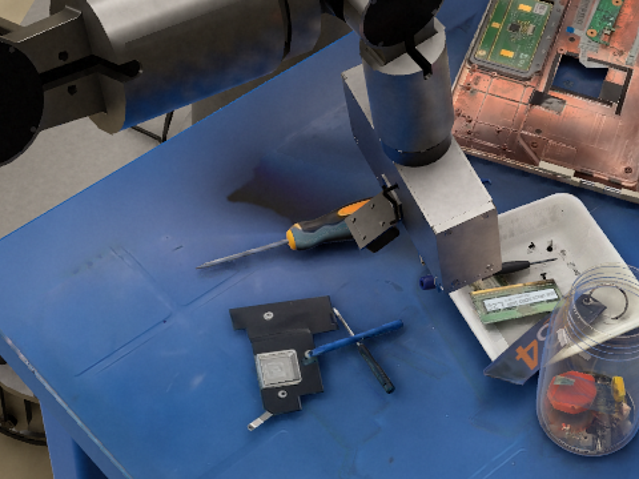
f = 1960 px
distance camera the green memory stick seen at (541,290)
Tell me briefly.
Close to 1.42 meters.

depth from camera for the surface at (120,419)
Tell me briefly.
1.35 meters or so.

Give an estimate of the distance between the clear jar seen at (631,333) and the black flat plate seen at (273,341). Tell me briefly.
roughly 0.25 meters

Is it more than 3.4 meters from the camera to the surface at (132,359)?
no

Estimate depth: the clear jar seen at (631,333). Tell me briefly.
Approximately 1.34 meters.

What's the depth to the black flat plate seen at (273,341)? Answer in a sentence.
The depth is 1.39 meters.

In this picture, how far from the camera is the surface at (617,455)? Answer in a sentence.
It's about 1.35 meters away.

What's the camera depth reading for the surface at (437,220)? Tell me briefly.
About 1.22 meters.

